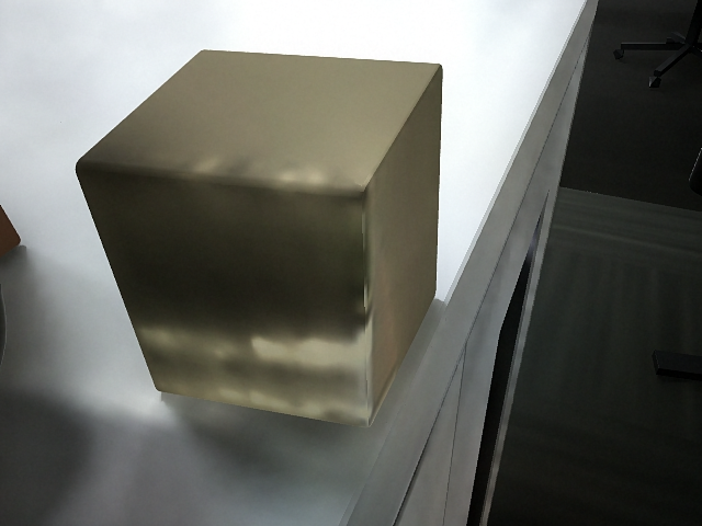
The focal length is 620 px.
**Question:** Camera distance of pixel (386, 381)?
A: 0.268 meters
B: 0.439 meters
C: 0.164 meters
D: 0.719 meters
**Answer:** C: 0.164 meters

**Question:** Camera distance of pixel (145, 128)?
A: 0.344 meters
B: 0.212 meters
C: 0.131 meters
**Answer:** C: 0.131 meters

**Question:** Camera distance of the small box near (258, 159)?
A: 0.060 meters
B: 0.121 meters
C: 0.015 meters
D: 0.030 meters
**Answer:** B: 0.121 meters

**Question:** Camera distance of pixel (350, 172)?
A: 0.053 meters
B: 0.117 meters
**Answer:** B: 0.117 meters

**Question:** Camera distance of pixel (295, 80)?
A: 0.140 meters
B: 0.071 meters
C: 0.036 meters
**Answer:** A: 0.140 meters

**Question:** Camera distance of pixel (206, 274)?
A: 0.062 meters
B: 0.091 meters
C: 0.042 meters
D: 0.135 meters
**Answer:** D: 0.135 meters

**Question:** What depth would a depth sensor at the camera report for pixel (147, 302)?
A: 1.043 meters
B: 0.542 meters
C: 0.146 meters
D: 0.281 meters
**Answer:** C: 0.146 meters

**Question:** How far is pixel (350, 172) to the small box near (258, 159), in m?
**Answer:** 0.019 meters

